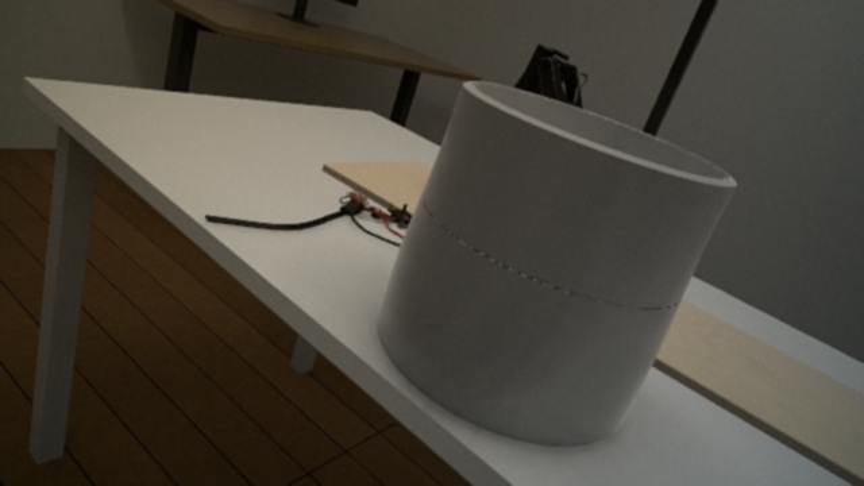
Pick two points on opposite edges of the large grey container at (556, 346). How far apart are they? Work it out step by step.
True size ≈ 22.6 cm
Opposite edges: (410, 221), (672, 322)
Size in the image = √((672 - 410)² + (322 - 221)²) = 281 px
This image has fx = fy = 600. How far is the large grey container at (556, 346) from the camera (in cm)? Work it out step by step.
Distance from the camera = focal length × true size / size in the image = 600 × 22.6 / 281 = 48.3 cm
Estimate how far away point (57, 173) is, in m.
0.95
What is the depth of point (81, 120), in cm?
81.0
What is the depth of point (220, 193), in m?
0.74
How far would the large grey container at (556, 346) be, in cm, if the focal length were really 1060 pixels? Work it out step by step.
Distance from the camera = focal length × true size / size in the image = 1060 × 22.6 / 281 = 85.3 cm
